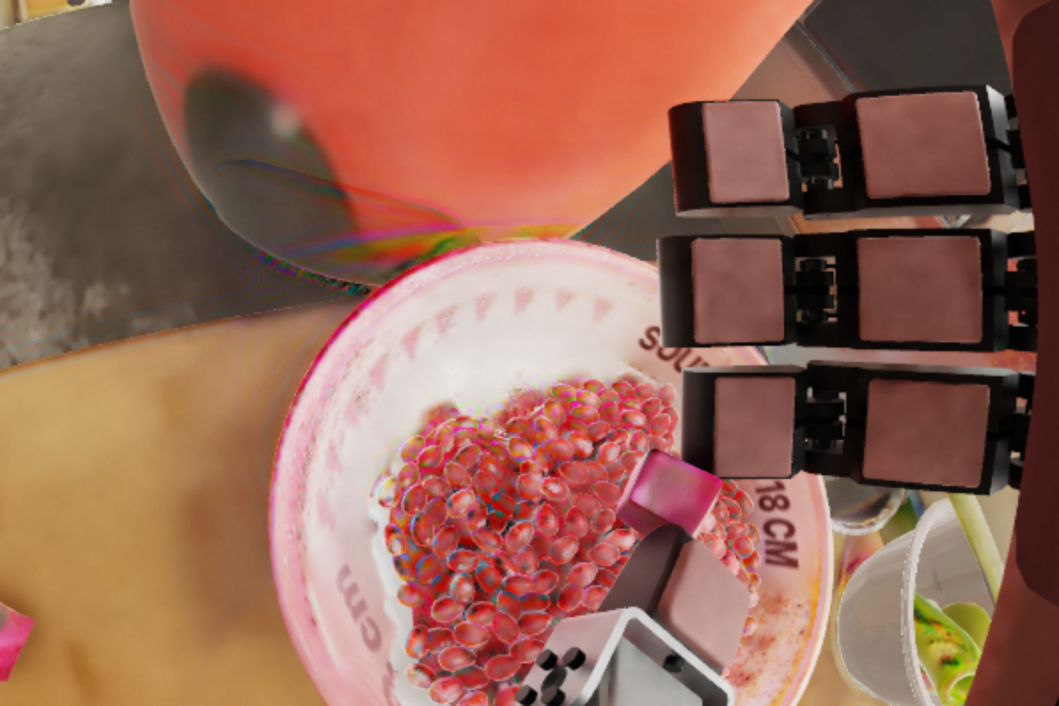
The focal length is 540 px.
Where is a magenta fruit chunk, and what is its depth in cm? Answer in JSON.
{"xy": [689, 502], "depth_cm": 11.6}
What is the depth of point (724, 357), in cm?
20.2
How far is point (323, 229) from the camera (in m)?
0.151
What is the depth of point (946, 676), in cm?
17.1
